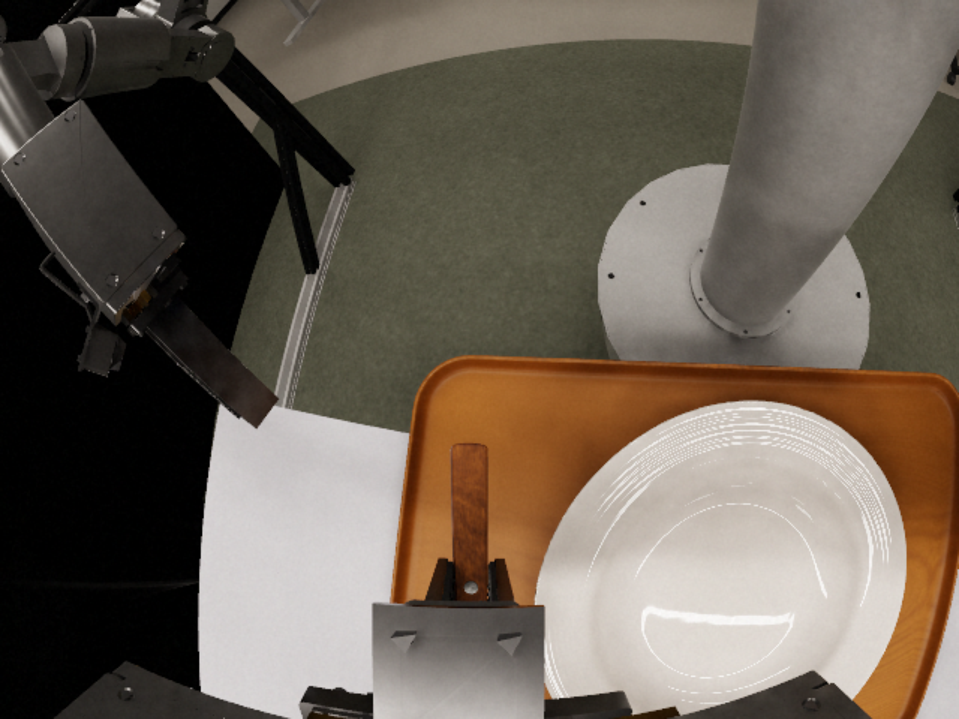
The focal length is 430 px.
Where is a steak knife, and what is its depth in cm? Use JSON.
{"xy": [475, 508], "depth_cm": 16.6}
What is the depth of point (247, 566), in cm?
29.7
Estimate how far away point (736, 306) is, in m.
0.537
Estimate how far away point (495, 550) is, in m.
0.238
